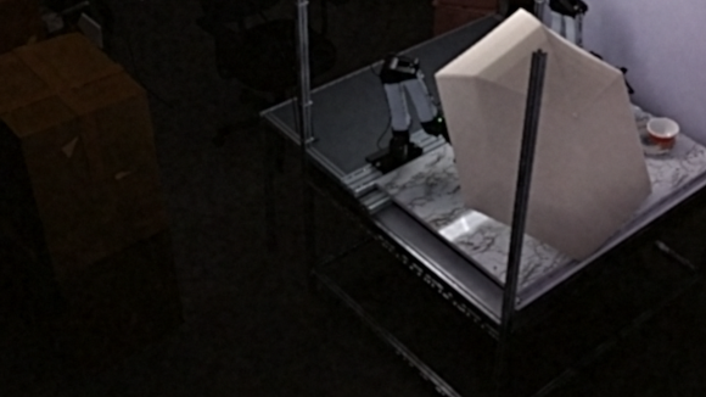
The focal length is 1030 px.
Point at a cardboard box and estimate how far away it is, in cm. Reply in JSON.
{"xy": [89, 119], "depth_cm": 322.6}
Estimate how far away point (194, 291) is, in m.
4.187
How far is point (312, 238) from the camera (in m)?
4.028
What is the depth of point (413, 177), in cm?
365.1
